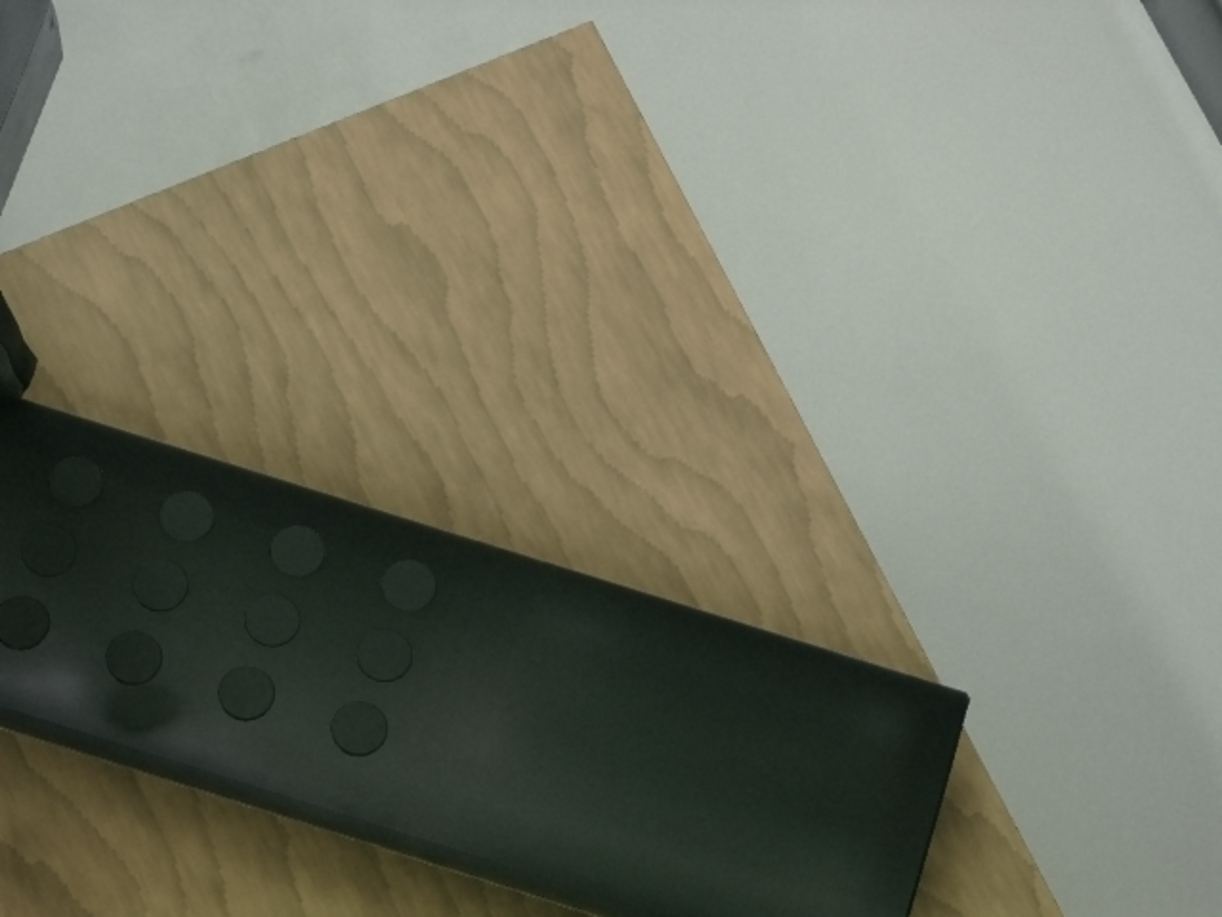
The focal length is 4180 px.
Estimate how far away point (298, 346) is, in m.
0.54
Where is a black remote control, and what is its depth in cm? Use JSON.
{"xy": [241, 656], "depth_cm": 49.5}
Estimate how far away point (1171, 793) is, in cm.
69.0
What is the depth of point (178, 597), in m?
0.50
